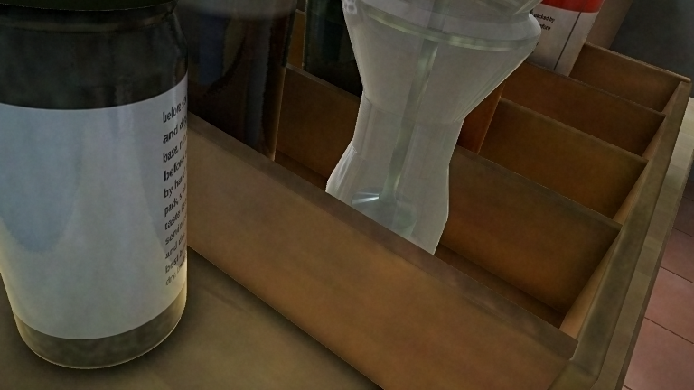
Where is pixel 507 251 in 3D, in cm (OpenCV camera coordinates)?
(5.8, 2.0, 18.2)

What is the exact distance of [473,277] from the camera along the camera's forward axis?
0.609 feet

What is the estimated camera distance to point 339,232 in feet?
0.438

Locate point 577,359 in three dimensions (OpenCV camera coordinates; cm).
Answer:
(4.9, 3.5, 10.8)

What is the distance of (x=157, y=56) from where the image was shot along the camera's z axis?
98 mm

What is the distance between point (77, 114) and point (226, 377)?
8.7cm

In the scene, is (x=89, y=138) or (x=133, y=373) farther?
(x=133, y=373)

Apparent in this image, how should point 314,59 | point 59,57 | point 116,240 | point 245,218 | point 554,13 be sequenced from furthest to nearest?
point 554,13 → point 314,59 → point 245,218 → point 116,240 → point 59,57

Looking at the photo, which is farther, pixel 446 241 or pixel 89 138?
pixel 446 241

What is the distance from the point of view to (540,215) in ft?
0.553

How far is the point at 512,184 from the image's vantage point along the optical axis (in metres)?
0.170

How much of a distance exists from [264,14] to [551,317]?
13.9cm

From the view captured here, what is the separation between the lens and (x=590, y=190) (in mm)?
218

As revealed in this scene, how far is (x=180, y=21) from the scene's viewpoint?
153 millimetres

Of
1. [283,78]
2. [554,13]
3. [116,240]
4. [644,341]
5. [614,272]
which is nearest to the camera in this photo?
[116,240]

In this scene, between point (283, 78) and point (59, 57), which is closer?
point (59, 57)

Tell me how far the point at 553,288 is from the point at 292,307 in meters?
0.091

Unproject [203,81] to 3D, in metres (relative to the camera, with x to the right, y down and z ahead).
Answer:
(-0.046, -0.036, 0.162)

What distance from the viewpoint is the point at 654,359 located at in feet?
4.633

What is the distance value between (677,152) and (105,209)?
0.356 meters

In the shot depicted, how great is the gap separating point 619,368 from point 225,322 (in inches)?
5.33

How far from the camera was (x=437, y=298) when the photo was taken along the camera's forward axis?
123mm
